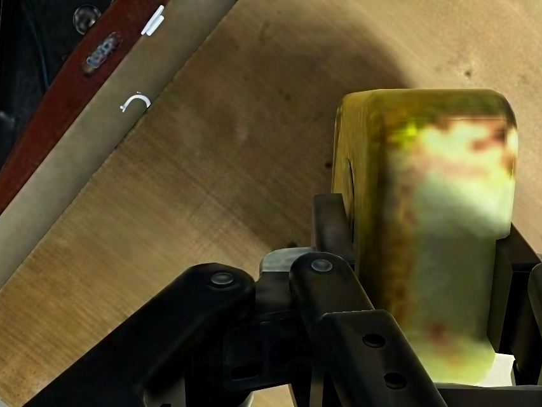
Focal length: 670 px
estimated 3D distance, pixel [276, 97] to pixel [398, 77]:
4.1 cm
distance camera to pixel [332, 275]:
12.0 cm
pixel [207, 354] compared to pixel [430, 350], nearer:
Pixel [207, 354]
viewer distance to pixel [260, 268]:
13.7 cm
